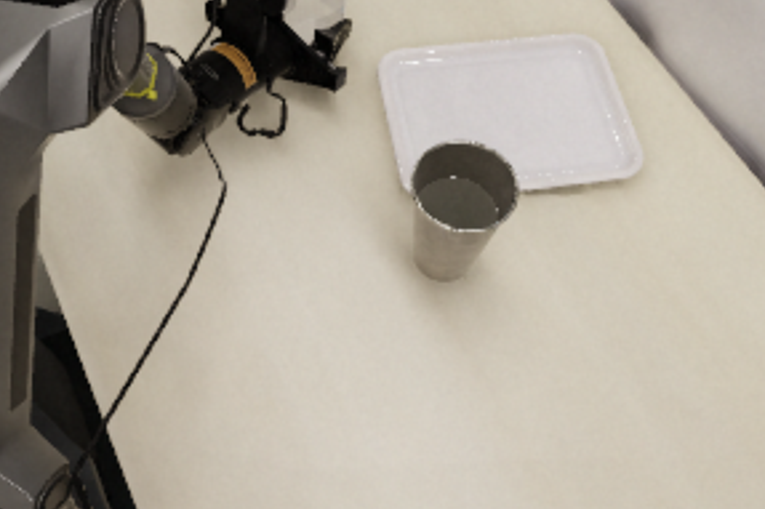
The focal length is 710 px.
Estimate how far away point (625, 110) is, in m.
0.76
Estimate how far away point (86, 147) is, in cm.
71.7
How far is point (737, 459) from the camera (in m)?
0.63
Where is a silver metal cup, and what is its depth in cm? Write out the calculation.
Pixel: (475, 185)
Endpoints: (465, 141), (465, 274)
Size in pixels = 274 - 141 = 133 px
Actual size: about 12.1 cm
Depth = focal length * actual size / size in pixels = 710 * 12.1 / 133 = 64.6 cm
